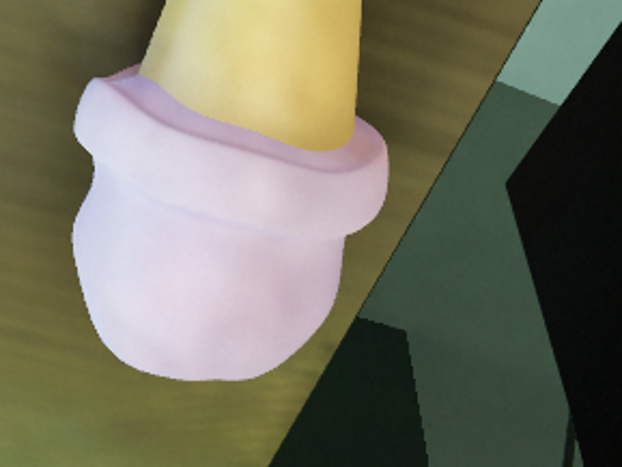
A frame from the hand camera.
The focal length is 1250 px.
please estimate depth for pixel (35,306)
(in centimeters) Digits only.
20.2

Which of the two, pixel (457,132) or the purple ice cream cone at pixel (209,285), is further from the camera?
pixel (457,132)

For this image, is pixel (349,65) less than 23 cm away from the camera? (Y/N)
Y

Is pixel (196,203) or is pixel (261,409) the farther one from the camera?
pixel (261,409)

What's the range from the camera to pixel (18,450) (centimeters)? Digits only.
22.4

From the camera, how far is pixel (354,274) (centimeters)? Digits only.
20.1

